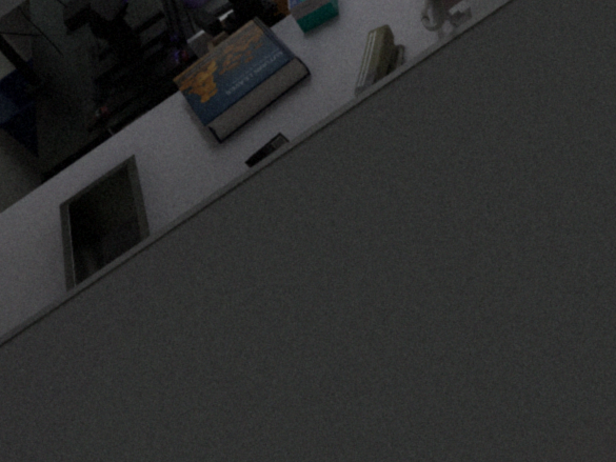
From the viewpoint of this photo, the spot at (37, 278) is 2.01 m away.
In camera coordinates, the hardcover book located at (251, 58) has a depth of 2.04 m.
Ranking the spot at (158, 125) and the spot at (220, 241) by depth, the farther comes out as the spot at (158, 125).
